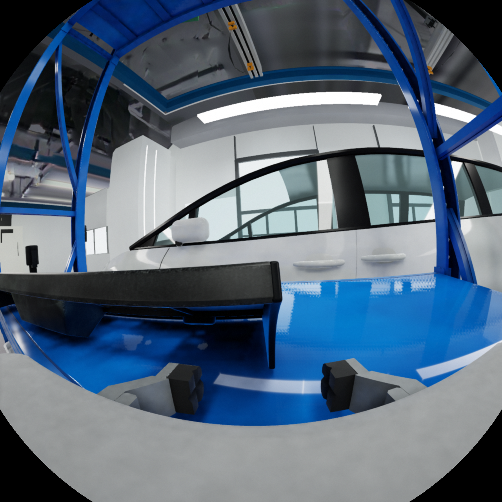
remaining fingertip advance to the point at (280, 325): 0.124m
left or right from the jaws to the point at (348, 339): right
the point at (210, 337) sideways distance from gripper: left by 0.048m
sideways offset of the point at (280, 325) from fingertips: right by 0.020m
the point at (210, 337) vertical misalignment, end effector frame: down by 0.016m
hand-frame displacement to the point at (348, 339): right by 0.077m / down by 0.012m / forward by 0.077m
